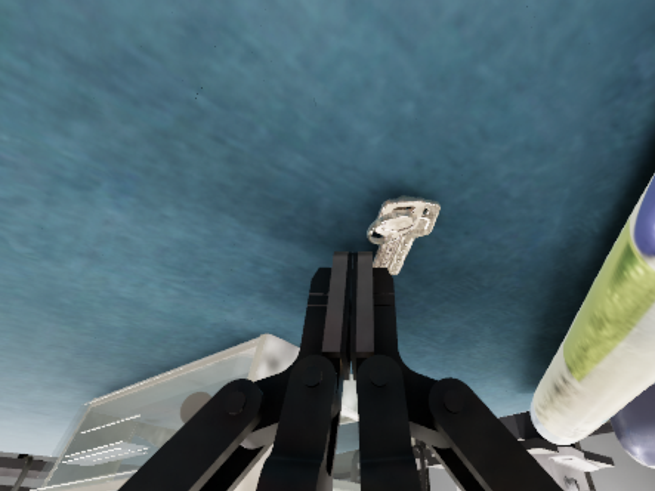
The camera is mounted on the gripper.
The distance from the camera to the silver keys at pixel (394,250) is 13.2 cm.
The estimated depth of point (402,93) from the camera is 8.6 cm.
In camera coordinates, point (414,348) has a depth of 21.1 cm.
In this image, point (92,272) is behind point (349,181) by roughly 5.8 cm.
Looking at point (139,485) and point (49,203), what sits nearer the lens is point (139,485).
